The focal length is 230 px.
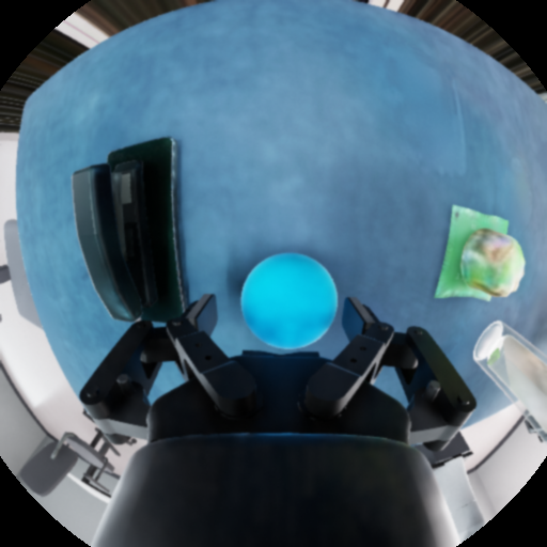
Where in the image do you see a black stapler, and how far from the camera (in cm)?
[109, 261], 11.5 cm

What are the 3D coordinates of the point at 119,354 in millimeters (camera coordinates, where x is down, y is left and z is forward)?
(33, 63, 74)

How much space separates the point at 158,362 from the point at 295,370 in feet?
0.24

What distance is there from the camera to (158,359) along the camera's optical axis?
0.10 m

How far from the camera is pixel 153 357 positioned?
0.319 feet

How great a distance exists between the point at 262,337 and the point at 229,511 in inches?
4.59

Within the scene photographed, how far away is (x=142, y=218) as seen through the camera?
0.15 m

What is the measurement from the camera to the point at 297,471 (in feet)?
0.07

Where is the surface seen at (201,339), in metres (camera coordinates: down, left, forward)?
(0.026, 0.028, 0.082)

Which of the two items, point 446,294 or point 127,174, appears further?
point 446,294

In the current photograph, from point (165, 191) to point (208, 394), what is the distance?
0.15 m

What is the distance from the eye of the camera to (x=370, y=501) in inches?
0.60

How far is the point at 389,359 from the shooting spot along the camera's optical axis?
3.83 inches

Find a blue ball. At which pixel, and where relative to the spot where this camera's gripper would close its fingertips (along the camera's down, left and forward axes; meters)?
[307, 295], offset (-0.010, -0.013, -0.034)

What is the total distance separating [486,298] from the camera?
171 millimetres

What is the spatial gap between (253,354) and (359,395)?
0.143 feet

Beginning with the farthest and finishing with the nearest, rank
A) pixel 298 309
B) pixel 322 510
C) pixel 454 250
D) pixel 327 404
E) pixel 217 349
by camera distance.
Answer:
1. pixel 454 250
2. pixel 298 309
3. pixel 217 349
4. pixel 327 404
5. pixel 322 510

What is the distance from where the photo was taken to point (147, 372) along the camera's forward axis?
9.1cm

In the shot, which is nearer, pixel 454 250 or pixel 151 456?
pixel 151 456
